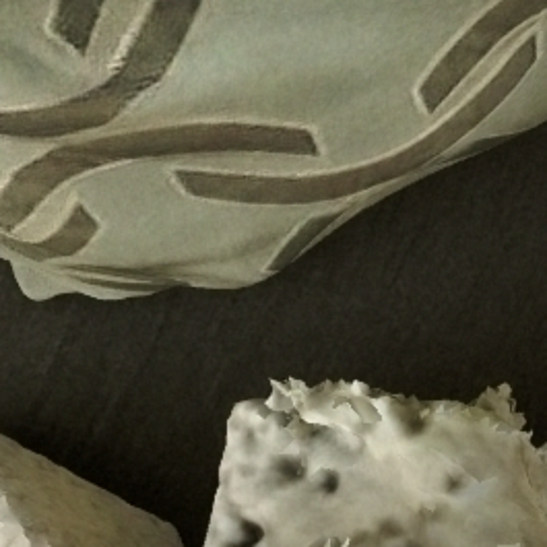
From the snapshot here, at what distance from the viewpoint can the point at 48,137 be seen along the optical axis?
180mm

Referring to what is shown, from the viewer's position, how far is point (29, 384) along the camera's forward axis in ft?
0.93

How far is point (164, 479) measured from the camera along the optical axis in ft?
0.98

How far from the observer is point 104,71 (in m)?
0.17

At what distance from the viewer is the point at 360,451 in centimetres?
18.6

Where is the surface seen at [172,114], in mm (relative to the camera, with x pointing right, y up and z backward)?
(-30, 48, -177)

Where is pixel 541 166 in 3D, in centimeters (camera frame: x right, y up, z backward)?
(15.5, 5.7, -32.1)

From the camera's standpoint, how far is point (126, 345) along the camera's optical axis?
29.4 centimetres

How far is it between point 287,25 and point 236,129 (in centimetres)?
3.9

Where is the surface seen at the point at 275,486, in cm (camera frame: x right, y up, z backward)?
(0.2, -7.2, -19.6)

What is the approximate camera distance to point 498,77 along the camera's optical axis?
18.3 cm

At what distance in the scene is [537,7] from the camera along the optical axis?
0.16 m

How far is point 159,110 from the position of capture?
6.91 inches
